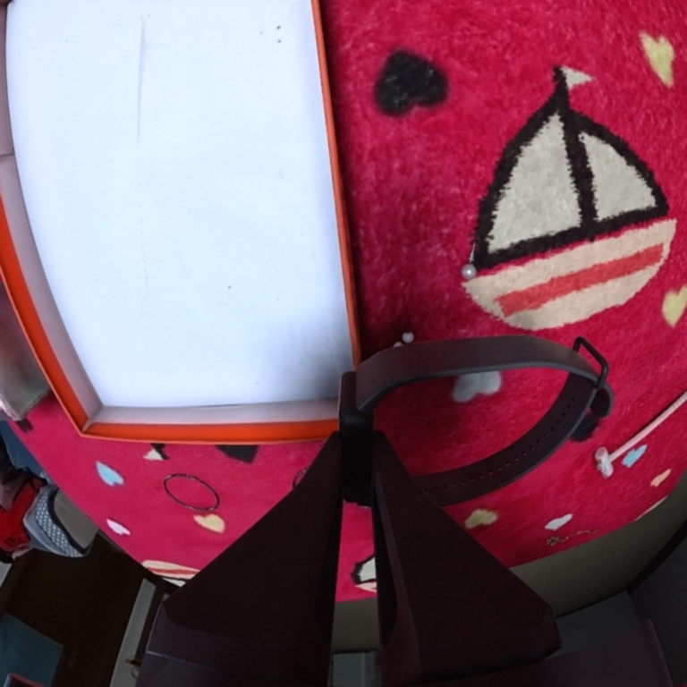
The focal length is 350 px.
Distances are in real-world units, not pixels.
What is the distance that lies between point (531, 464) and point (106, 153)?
9.19 inches

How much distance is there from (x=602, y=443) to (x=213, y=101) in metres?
0.337

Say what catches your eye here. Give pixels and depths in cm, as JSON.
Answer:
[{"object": "black fitness band", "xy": [393, 363], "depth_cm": 9.6}, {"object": "small wooden mallet", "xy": [604, 457], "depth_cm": 21.8}]

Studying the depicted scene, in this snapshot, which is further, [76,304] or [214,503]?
[214,503]

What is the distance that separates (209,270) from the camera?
0.160 meters

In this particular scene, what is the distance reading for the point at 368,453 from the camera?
97mm

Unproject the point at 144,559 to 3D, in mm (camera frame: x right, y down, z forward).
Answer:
(-268, 290, 360)

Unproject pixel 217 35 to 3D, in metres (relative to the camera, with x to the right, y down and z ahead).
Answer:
(-0.054, -0.132, 0.104)

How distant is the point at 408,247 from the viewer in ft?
0.515

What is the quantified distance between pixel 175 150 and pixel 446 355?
0.143m

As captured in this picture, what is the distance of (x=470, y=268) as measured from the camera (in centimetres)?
15.3

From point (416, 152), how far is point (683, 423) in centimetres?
34.4

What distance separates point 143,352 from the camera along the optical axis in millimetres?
184

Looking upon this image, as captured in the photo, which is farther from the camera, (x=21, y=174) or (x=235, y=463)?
(x=235, y=463)

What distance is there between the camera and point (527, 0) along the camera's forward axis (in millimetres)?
91

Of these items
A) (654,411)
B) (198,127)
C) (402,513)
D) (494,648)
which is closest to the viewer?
(494,648)

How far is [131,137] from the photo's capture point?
0.127 m

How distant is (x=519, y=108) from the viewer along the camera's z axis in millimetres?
120
